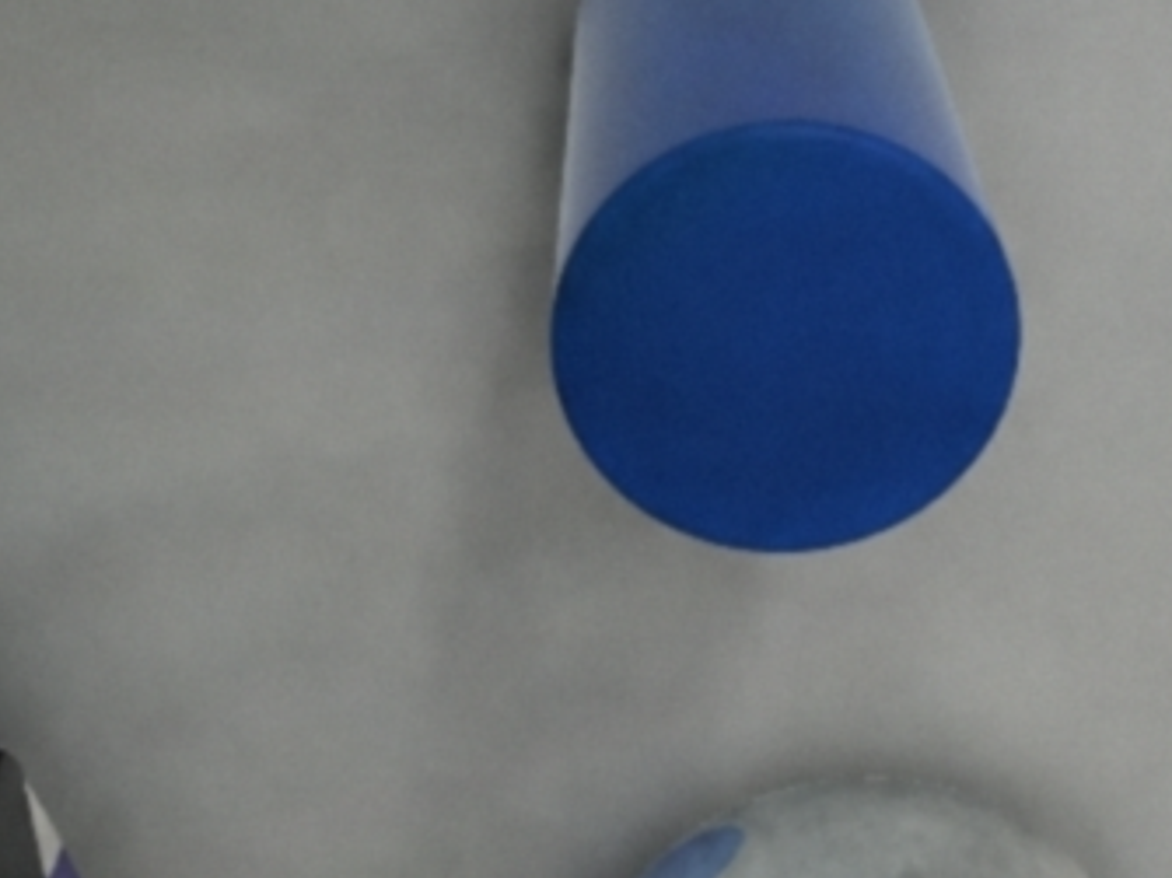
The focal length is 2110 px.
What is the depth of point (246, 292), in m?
0.20
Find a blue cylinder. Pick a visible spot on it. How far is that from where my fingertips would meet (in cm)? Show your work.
Where the fingertips would meet: at (802, 840), depth ≈ 9.5 cm
Blue cylinder: at (774, 320), depth ≈ 13.1 cm
Ahead = object depth - fingertip depth = 13.1 - 9.5 = 3.6 cm
Right of the fingertips ≈ 0.1 cm
Down from the fingertips ≈ -3.0 cm
Total distance = √(ahead² + right² + down²) = √(3.6² + 0.1² + (-3.0)²) = 4.7 cm
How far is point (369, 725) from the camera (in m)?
0.22
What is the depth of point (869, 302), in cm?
13.0
